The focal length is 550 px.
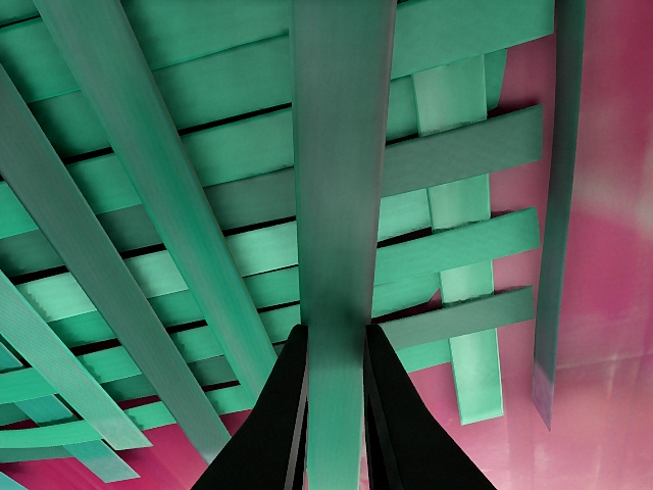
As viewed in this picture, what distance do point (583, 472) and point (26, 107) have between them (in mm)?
263

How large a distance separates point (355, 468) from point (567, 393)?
9.7cm

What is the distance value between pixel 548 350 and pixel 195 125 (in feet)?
0.43

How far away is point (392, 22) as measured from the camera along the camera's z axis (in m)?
0.08

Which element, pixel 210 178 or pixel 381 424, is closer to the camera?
pixel 381 424

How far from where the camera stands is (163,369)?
0.579 feet

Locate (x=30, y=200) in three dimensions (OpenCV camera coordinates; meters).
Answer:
(-0.071, -0.011, 0.132)

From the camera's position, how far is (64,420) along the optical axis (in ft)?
0.66

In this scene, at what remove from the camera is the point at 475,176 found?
5.54 inches

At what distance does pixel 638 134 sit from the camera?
5.42 inches

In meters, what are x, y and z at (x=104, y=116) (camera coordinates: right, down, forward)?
(-0.047, -0.027, 0.117)

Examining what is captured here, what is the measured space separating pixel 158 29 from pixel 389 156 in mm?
58

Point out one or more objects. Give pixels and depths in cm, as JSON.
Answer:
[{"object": "green strip", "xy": [82, 393], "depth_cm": 18.5}]

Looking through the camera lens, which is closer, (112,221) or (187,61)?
(187,61)

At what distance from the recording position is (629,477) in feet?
0.84

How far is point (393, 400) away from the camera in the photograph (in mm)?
95

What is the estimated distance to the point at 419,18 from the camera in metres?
0.11

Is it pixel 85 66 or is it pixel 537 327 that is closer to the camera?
pixel 85 66
